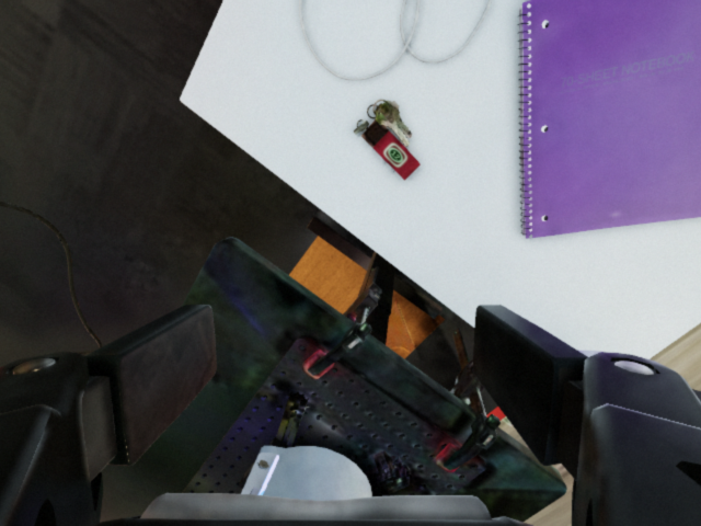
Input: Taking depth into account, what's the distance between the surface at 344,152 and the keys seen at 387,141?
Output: 2.4 inches
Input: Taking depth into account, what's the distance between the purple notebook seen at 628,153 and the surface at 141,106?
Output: 58.2 inches
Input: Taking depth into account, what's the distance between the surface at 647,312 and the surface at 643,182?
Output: 7.2 inches
